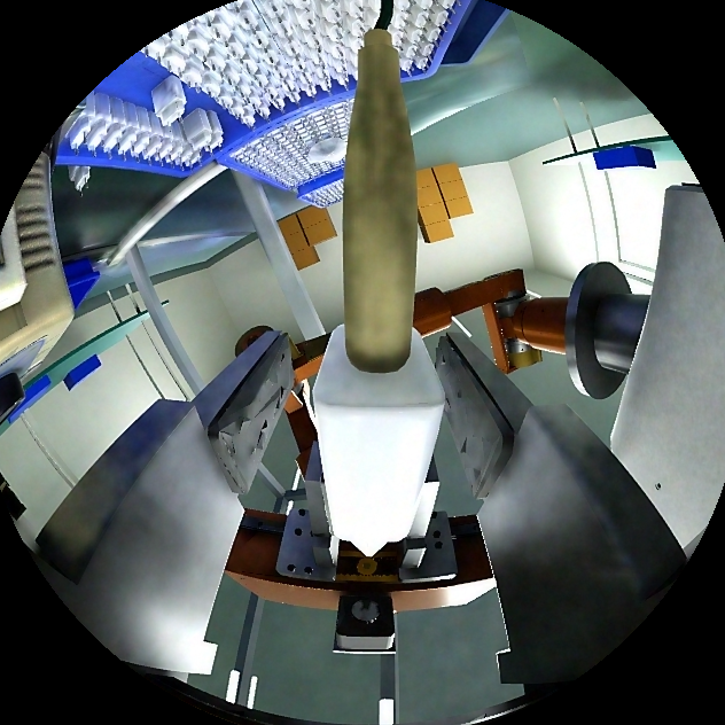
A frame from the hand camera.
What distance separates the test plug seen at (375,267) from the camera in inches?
1.6 in
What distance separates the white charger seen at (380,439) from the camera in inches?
1.8 in
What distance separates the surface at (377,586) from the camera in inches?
3.8 in
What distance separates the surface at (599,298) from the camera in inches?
7.9 in
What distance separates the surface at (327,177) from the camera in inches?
33.0 in
